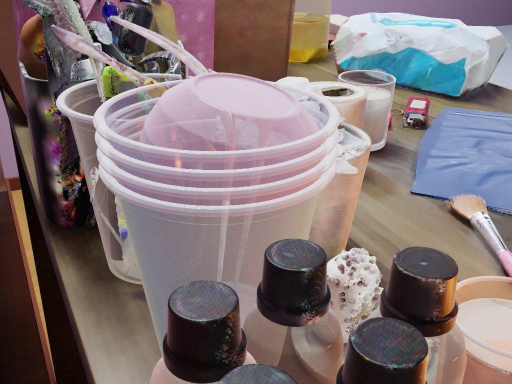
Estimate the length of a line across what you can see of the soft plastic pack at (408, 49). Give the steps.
Physical span: about 20.4 cm
Edge pixels: (335, 35), (496, 67)
Span in pixels = sqrt((496 - 335)^2 + (67 - 35)^2) = 164 px
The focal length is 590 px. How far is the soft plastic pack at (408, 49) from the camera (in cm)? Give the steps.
Depth = focal length * physical span / span in pixels = 590 * 20.4 / 164 = 73.4 cm
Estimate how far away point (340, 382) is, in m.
0.159
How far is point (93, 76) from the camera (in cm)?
36.4
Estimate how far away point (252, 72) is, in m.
0.715
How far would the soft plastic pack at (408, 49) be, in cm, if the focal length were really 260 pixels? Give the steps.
Depth = focal length * physical span / span in pixels = 260 * 20.4 / 164 = 32.3 cm
